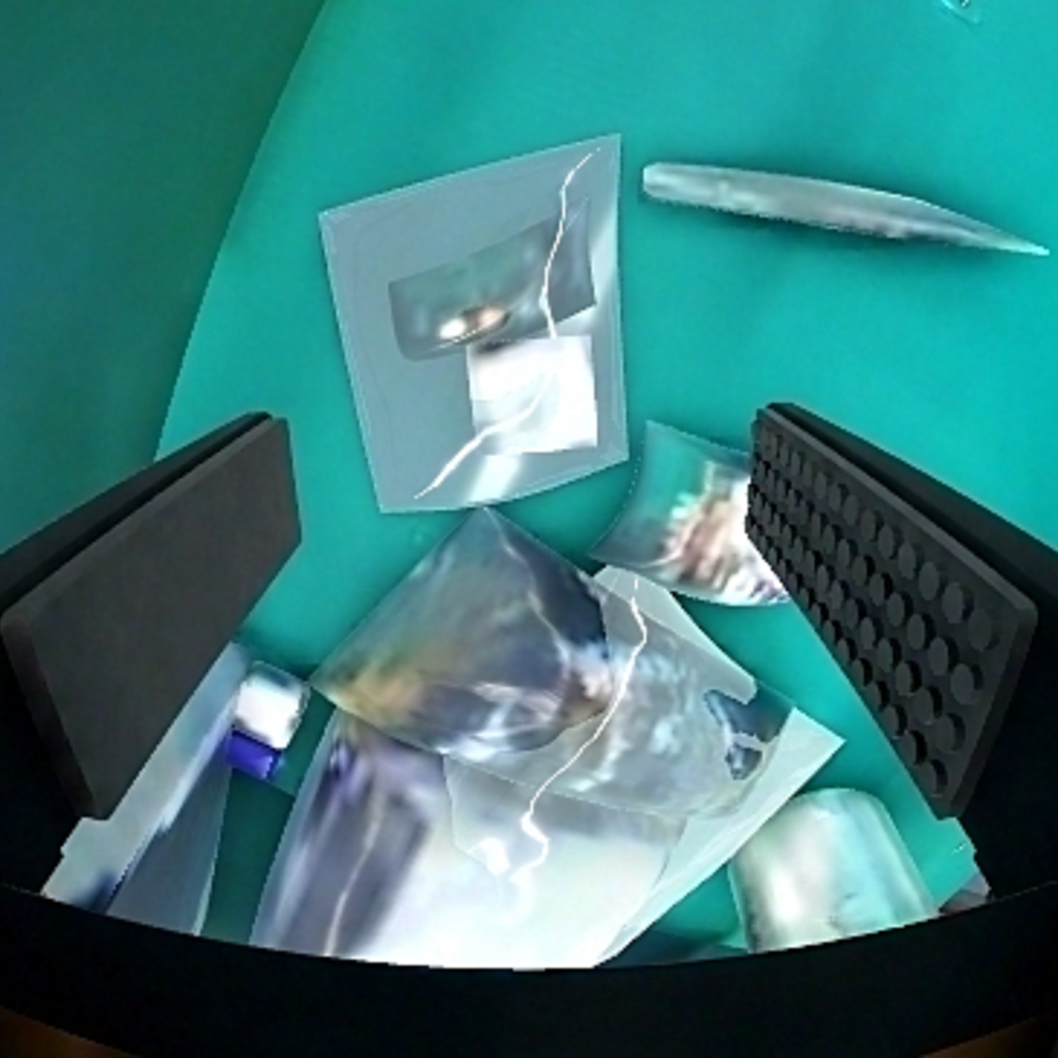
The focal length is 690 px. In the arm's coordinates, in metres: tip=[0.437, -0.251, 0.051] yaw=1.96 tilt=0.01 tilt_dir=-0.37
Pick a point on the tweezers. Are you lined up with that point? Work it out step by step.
Tweezers: pixel (697, 184)
Going straight down, the gripper lands at: (521, 412)
Gap right in the image: about 0.038 m
Gap up in the image: about 0.047 m
Image right, in the arm's axes = (cos(yaw), sin(yaw)) = (cos(1.96), sin(1.96)) = (-0.379, 0.925)
Image up, in the arm's axes = (-sin(yaw), cos(yaw)) = (-0.925, -0.379)
Move = gap right * image right + gap up * image up = 0.038 * (-0.379, 0.925) + 0.047 * (-0.925, -0.379) = (-0.058, 0.017) m
Target = tip + move = (0.437, -0.251) + (-0.058, 0.017) = (0.379, -0.234) m
Distance to move = sqrt((-0.058)^2 + 0.017^2) = 0.060 m
Lined up (within 0.02 m)? 0.060 >= 0.02, so no
